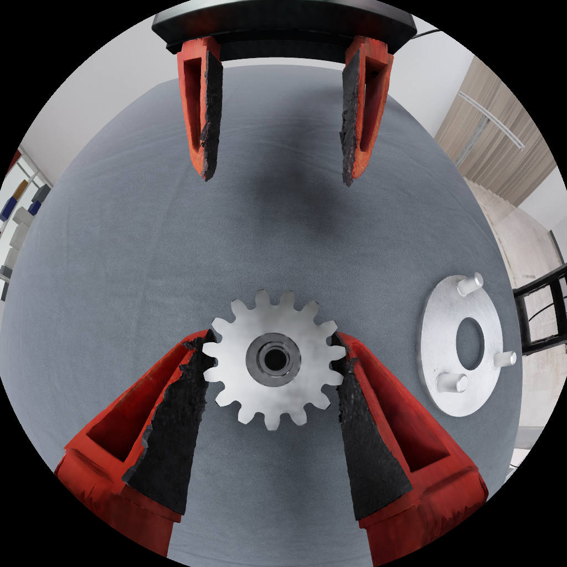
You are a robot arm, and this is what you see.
1. i need the depth for the silver gear near x=314, y=337
Options: 5.7 cm | 9.3 cm | 3.5 cm
5.7 cm
2. Farther one, the silver plate near x=444, y=381 or the spot at pixel x=278, y=147?
Options: the spot at pixel x=278, y=147 | the silver plate near x=444, y=381
the spot at pixel x=278, y=147
3. The spot at pixel x=190, y=159 is it farther from camera than the spot at pixel x=161, y=211?
Options: Yes | No
Yes
4. Which of these two is further from the camera: the spot at pixel x=64, y=210, the spot at pixel x=376, y=287?
Options: the spot at pixel x=64, y=210 | the spot at pixel x=376, y=287
the spot at pixel x=64, y=210
5. Tell me the distance from the camera to the spot at pixel x=97, y=276.
Options: 23.5 cm | 9.7 cm | 6.2 cm | 15.1 cm
15.1 cm
6. What distance separates the spot at pixel x=198, y=305 from the camera?
Options: 24.7 cm | 14.5 cm | 42.2 cm | 72.0 cm
14.5 cm
